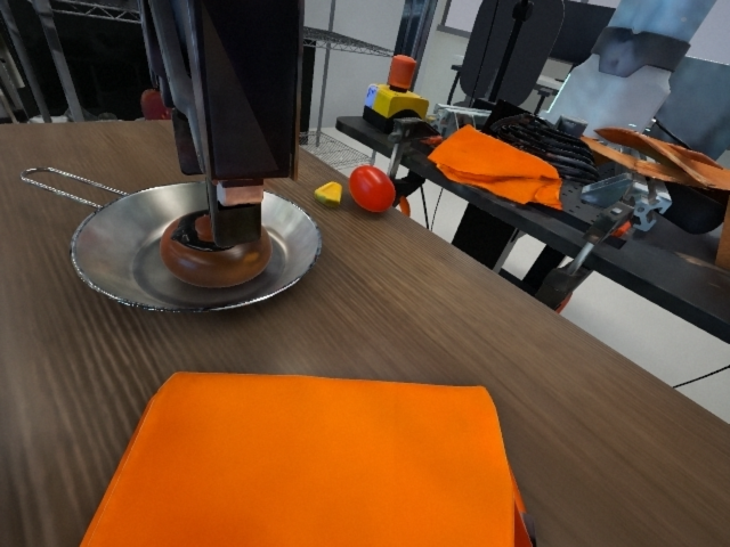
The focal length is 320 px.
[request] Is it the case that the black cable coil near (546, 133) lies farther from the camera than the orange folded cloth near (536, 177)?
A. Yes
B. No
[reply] A. Yes
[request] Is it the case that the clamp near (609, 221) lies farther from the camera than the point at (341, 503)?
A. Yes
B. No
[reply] A. Yes
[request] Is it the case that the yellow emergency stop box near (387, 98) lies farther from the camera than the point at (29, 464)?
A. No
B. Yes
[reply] B. Yes
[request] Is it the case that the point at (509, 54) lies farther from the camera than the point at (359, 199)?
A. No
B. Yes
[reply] B. Yes
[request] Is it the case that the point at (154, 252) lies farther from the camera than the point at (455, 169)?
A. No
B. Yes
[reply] A. No
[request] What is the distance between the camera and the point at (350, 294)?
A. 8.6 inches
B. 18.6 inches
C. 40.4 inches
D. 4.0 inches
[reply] A. 8.6 inches
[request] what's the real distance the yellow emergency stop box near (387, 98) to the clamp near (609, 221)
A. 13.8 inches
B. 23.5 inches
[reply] A. 13.8 inches
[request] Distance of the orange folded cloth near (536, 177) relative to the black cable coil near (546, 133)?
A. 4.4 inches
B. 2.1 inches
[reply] A. 4.4 inches
